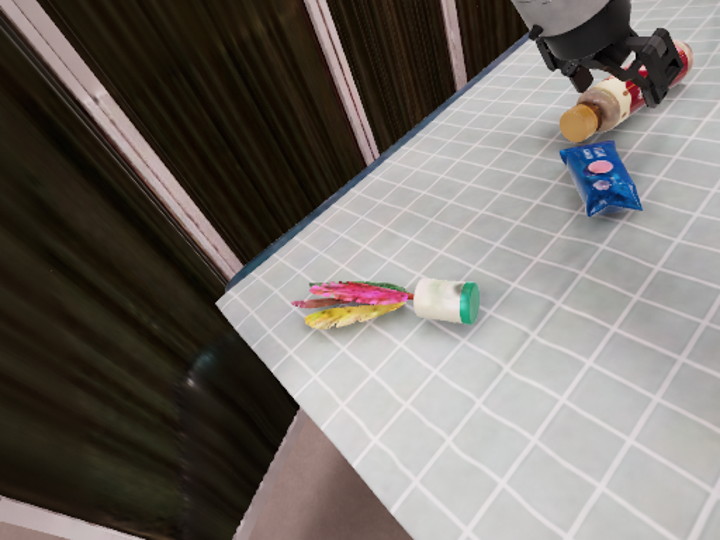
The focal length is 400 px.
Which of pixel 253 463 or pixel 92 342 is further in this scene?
pixel 253 463

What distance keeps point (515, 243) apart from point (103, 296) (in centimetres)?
56.2

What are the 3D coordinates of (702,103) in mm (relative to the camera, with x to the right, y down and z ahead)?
(403, -196, 466)

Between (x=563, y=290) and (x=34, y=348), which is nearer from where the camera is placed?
(x=563, y=290)

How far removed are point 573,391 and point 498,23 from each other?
48.26 inches

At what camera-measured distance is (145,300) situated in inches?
24.75

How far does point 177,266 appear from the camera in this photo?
0.669 metres

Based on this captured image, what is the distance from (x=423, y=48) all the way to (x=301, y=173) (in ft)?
1.825

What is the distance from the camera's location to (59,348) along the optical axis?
53.2cm

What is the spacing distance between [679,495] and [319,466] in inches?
39.38

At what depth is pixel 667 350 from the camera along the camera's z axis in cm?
29.9

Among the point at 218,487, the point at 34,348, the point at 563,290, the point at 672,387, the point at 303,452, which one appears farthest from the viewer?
the point at 303,452

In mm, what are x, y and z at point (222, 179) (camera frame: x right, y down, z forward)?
(-268, -177, 773)

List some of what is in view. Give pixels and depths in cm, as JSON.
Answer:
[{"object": "blue pouch", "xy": [606, 186], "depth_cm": 37.9}, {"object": "colourful feather shuttlecock", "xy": [436, 293], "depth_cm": 36.3}]

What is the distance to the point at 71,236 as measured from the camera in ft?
1.750

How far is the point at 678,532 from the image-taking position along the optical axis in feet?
0.759

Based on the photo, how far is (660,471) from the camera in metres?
0.253

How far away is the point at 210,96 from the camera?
0.711 metres
